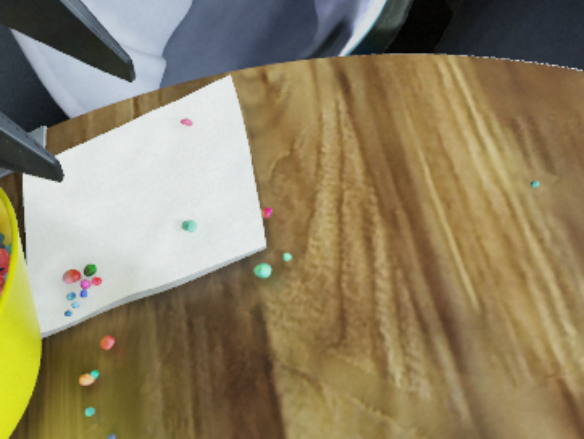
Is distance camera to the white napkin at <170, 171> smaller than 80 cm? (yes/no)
yes
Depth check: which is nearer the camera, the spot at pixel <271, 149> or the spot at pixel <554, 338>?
the spot at pixel <554, 338>
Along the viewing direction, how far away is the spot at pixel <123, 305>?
47.8 cm
